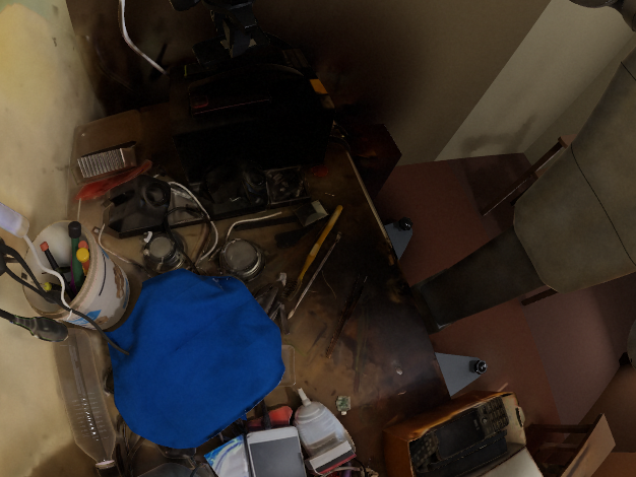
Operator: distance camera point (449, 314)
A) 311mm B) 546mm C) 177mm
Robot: B)
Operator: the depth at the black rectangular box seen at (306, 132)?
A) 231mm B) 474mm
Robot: B)
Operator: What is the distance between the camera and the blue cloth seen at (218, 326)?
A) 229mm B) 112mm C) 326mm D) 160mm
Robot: C)
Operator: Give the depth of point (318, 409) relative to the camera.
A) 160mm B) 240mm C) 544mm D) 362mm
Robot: D)
